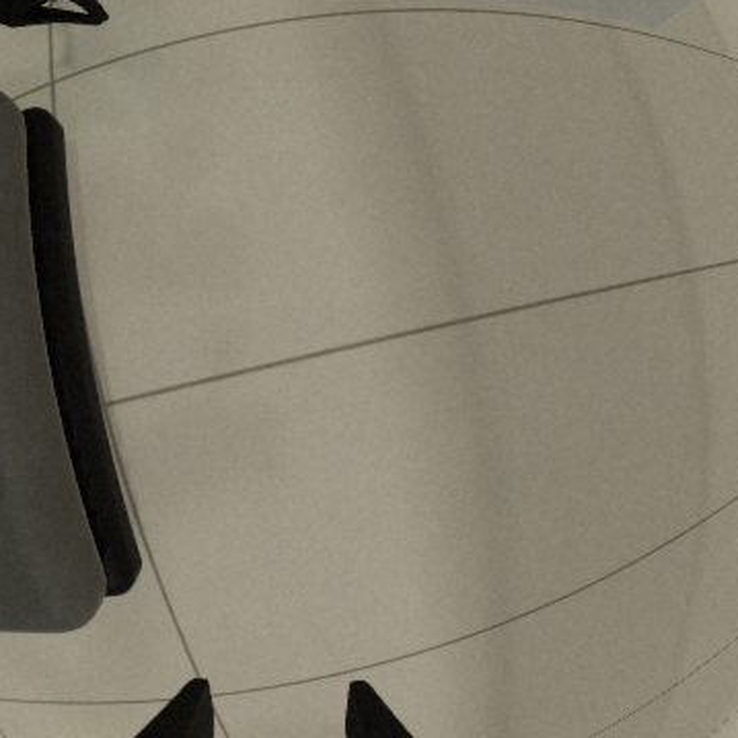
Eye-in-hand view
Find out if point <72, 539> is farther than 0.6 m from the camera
No
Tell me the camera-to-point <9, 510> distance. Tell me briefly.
About 0.244 m from the camera.
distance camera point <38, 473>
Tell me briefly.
The depth is 0.262 m.
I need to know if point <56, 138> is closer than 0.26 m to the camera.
No
